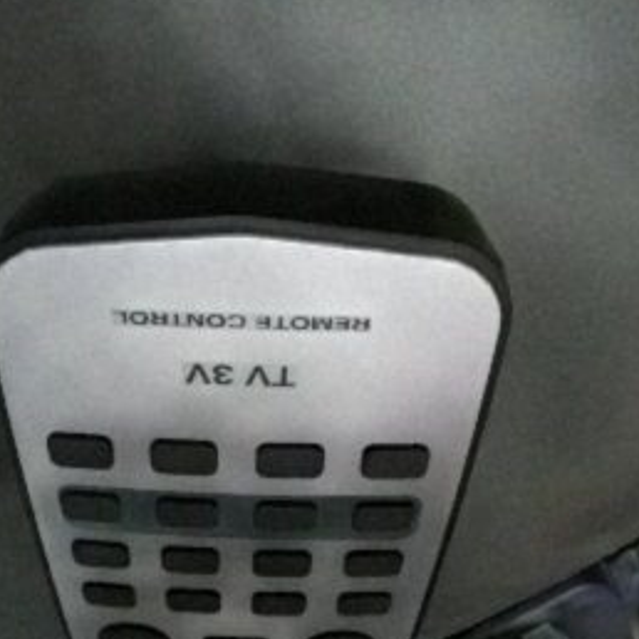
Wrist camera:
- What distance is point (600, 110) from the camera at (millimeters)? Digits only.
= 152
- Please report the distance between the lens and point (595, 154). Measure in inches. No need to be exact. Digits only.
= 6
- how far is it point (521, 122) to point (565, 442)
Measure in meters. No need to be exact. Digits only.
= 0.10
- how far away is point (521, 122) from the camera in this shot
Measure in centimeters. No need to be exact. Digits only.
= 15
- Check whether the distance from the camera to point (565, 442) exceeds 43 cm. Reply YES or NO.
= NO
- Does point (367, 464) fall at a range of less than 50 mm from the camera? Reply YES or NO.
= NO
